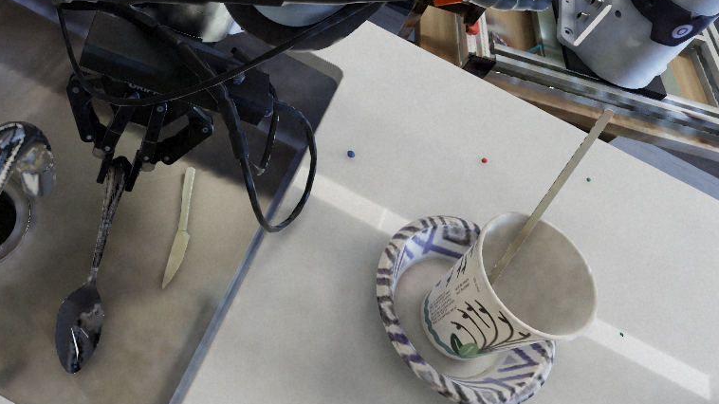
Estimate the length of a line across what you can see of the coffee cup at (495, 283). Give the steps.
Actual size ≈ 12.4 cm
Opposite edges: (424, 297), (589, 266)
Size in the image = √((589 − 424)² + (297 − 266)²) = 168 px
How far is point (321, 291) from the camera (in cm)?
44.8
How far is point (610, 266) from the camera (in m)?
0.538
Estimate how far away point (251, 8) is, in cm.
31.6
